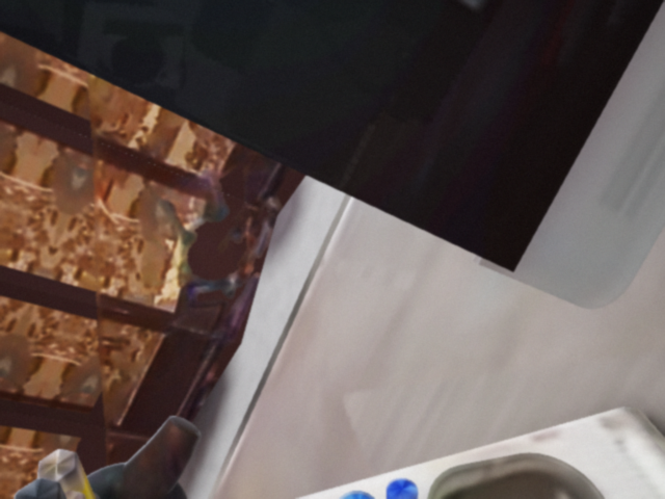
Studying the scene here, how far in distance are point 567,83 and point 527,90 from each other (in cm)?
1.1

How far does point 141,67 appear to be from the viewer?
0.357 feet

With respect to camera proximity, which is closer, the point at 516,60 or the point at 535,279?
the point at 516,60

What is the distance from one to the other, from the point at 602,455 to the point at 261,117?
16.0 centimetres

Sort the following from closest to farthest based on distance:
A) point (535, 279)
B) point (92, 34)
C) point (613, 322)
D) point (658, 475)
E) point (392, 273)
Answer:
point (92, 34), point (535, 279), point (658, 475), point (613, 322), point (392, 273)

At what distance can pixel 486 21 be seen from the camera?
0.13 meters

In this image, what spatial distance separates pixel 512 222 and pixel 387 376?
0.21 metres

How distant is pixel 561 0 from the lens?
131 millimetres

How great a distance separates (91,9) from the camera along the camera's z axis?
10.4 cm

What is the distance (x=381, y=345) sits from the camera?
0.35m

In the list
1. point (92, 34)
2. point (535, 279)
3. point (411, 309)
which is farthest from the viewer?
point (411, 309)

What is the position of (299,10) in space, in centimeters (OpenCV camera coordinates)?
(-0.6, -4.6, 11.4)

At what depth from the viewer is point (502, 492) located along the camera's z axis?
199mm

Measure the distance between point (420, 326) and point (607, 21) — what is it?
0.715 feet

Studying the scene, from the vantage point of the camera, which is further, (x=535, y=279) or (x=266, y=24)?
(x=535, y=279)

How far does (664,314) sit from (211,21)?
0.20m

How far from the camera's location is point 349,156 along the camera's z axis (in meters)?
0.13

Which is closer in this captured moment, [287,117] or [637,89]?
[287,117]

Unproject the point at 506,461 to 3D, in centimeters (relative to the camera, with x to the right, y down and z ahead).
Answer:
(5.5, 6.7, 18.9)

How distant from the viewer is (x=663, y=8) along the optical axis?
0.14m

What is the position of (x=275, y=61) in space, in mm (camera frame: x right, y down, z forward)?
(-11, -37, 116)

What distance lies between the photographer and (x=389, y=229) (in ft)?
1.26

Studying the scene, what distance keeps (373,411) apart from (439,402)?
5.2 centimetres
